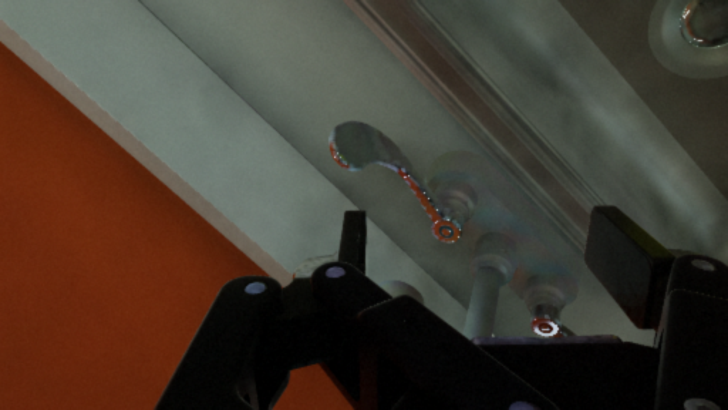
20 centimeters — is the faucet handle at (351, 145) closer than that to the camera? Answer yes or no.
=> no
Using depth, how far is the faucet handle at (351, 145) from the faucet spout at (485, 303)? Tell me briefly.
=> 13.3 centimeters
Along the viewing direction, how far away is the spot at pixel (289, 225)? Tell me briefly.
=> Roughly 36.2 centimeters.
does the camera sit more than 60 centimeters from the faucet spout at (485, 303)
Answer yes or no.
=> no
